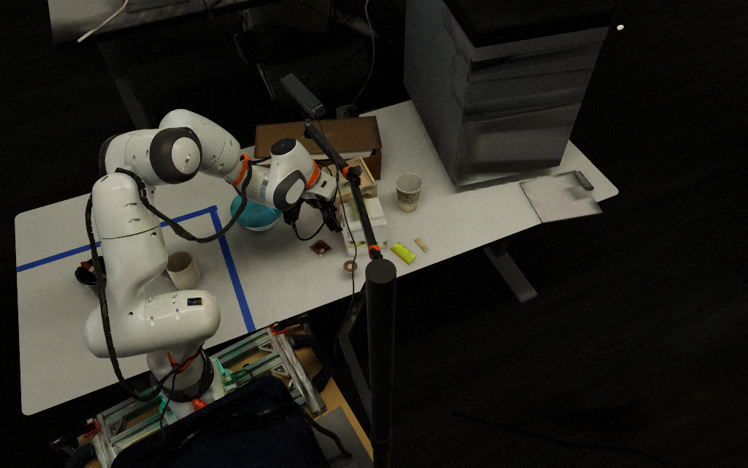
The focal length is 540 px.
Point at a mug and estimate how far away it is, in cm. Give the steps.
Pixel: (181, 273)
Edges: (173, 283), (192, 256)
Size in the image = √((192 − 173)² + (283 − 256)²) = 33 px
Actual size ≈ 10.2 cm
Depth = focal length × actual size ÷ size in the image = 540 × 10.2 ÷ 33 = 166.9 cm
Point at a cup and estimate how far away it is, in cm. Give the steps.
Pixel: (406, 181)
Edges: (409, 172), (409, 212)
Size in the image = 212 − 172 = 40 px
Actual size ≈ 13.5 cm
Depth = focal length × actual size ÷ size in the image = 540 × 13.5 ÷ 40 = 182.2 cm
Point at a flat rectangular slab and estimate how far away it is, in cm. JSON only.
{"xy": [560, 196], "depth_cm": 186.3}
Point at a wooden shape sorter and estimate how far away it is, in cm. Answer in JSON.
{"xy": [370, 191], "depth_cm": 173.7}
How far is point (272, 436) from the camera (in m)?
1.123
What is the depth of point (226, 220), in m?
1.822
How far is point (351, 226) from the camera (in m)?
1.632
